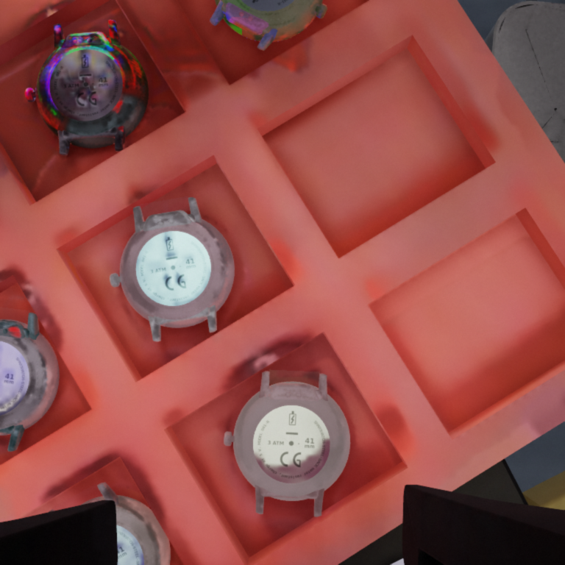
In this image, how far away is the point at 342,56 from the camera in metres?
0.249

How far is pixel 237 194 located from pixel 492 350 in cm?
11.1

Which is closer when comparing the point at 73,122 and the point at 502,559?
the point at 502,559

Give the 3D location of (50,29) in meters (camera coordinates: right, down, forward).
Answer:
(-0.090, -0.098, 0.261)

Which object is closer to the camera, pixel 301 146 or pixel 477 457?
pixel 477 457

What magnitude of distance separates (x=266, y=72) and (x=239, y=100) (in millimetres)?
15

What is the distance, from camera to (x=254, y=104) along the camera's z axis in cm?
24.9

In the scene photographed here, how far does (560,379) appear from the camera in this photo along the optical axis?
24.0 centimetres

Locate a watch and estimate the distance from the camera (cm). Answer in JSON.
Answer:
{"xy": [90, 104], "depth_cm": 25.0}

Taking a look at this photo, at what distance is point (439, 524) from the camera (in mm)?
103

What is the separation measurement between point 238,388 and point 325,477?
4.5 cm

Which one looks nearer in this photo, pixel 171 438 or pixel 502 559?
pixel 502 559

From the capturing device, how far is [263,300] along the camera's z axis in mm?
255

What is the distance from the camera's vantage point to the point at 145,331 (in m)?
0.255

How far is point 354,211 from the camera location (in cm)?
25.6

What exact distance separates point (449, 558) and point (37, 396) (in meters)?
0.184

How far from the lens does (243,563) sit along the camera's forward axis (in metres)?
0.236

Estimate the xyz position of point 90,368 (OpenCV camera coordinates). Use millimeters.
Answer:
(-69, 31, 243)
